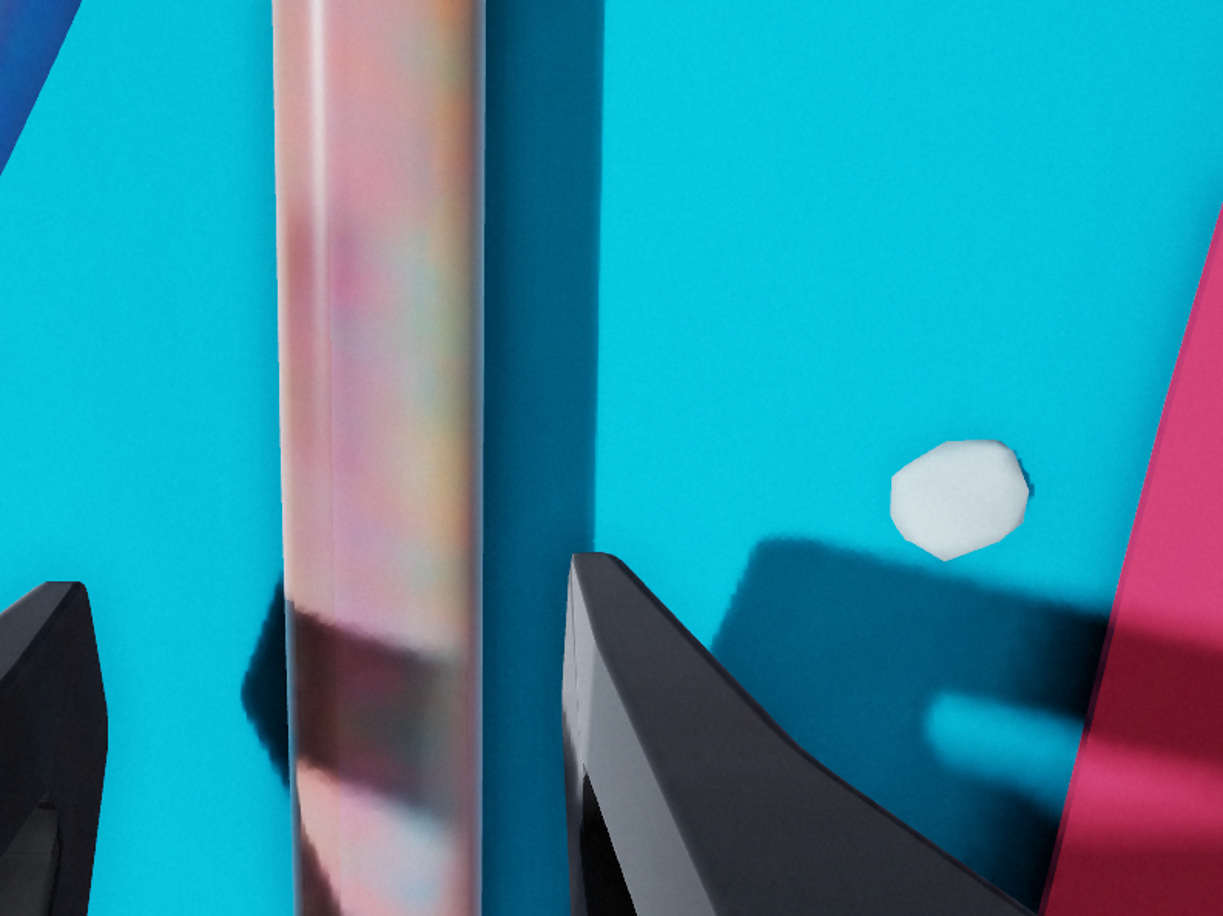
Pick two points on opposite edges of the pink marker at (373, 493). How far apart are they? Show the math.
Physical size ≈ 1.4 cm
Endpoints: (282, 493), (482, 493)
Apparent size = 482 - 282 = 200 px
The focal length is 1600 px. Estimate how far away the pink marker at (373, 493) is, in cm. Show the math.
Depth = focal length · physical size / apparent size = 1600 · 1.4 / 200 = 11.2 cm
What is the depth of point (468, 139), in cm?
10.6
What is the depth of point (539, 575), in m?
0.126
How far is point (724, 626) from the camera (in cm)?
12.7
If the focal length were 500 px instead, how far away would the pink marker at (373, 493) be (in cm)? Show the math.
Depth = focal length · physical size / apparent size = 500 · 1.4 / 200 = 3.5 cm
